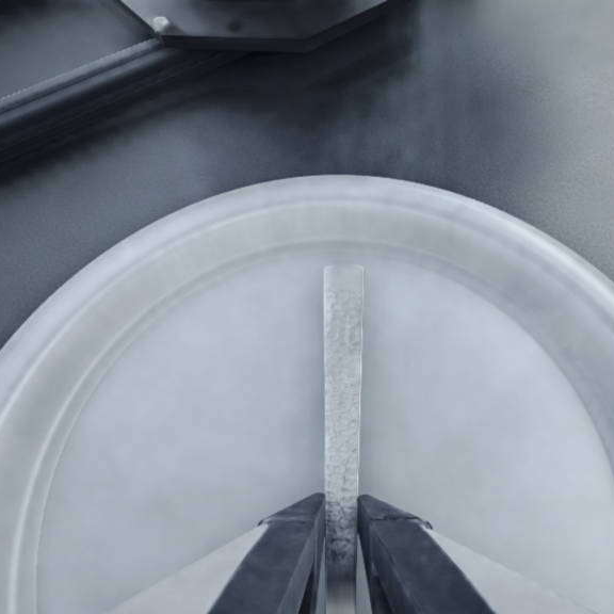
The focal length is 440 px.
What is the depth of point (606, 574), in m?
0.14
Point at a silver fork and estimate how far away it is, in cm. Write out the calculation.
Pixel: (336, 443)
Endpoints: (324, 438), (360, 438)
Apparent size = 360 - 324 = 36 px
Actual size ≈ 1.1 cm
Distance from the camera = focal length · actual size / apparent size = 440 · 1.1 / 36 = 13.4 cm
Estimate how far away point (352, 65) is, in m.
0.28
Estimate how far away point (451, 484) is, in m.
0.15
